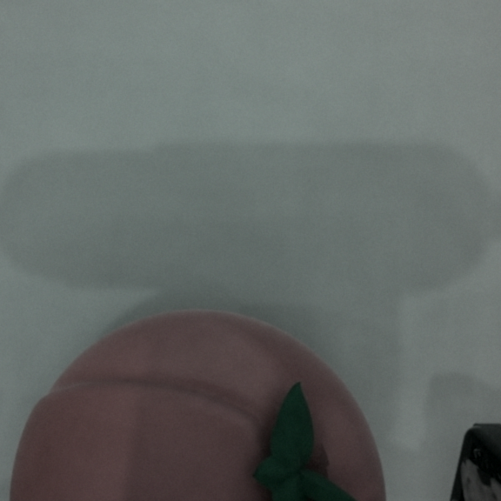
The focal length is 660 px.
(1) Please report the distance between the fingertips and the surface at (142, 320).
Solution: About 2.7 centimeters.
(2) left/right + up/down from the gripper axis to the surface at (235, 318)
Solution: 0.9 centimeters right / 2.7 centimeters up.
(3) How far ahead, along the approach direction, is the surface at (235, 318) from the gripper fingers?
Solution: About 0.5 centimeters.
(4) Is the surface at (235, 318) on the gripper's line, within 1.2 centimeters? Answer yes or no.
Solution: No.
